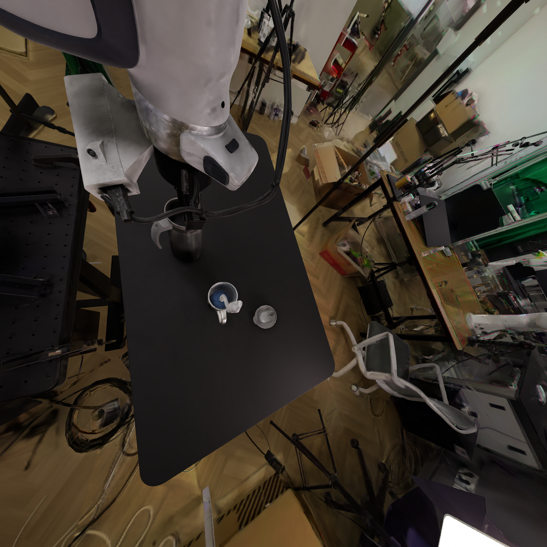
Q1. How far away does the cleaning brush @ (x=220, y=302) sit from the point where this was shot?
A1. In camera coordinates, the cleaning brush @ (x=220, y=302) has a depth of 0.500 m.

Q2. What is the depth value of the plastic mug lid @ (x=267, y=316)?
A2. From the viewpoint of this photo, the plastic mug lid @ (x=267, y=316) is 0.641 m away.

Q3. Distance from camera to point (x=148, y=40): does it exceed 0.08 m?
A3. Yes.

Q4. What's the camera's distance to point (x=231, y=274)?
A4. From the viewpoint of this photo, point (x=231, y=274) is 0.638 m away.

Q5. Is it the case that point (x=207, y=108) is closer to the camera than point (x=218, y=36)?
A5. No.

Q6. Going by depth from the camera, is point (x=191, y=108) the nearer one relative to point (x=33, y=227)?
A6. Yes.

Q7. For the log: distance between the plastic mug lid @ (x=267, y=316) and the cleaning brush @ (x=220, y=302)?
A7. Measured point to point, the plastic mug lid @ (x=267, y=316) and the cleaning brush @ (x=220, y=302) are 0.212 m apart.

